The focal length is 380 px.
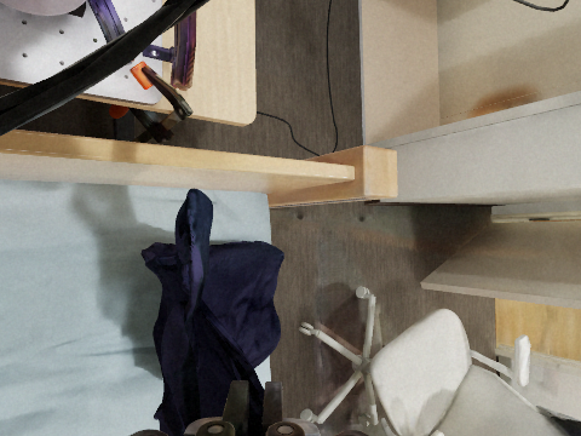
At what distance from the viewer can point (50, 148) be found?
277 millimetres

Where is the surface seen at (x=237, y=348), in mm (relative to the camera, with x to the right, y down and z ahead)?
(-26, 64, 181)

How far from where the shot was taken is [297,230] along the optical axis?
65.58 inches

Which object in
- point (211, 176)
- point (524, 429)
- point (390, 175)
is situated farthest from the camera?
point (524, 429)

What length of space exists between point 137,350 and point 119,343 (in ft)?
0.082

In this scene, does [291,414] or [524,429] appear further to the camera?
[291,414]

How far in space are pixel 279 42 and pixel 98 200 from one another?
4.662ft

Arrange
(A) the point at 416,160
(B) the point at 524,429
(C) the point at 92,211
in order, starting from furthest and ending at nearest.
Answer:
(A) the point at 416,160, (B) the point at 524,429, (C) the point at 92,211

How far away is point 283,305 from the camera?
5.267 ft

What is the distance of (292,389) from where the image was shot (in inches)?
63.63

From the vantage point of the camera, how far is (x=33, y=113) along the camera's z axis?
0.358 ft

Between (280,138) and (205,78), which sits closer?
(205,78)

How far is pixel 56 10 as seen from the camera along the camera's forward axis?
433 mm

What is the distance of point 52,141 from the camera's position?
0.913 ft

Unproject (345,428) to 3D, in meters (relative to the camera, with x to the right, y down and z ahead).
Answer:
(0.262, 1.014, 1.803)

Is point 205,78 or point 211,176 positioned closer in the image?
point 211,176

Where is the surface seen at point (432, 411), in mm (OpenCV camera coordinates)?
(553, 756, 1479)

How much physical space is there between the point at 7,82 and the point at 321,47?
156.0 centimetres

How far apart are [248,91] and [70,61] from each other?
28.0 cm

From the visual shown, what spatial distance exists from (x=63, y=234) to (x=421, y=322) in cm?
139.0

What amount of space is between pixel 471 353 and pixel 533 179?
783mm

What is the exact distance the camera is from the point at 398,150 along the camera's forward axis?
178.6 cm

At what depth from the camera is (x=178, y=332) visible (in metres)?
0.146
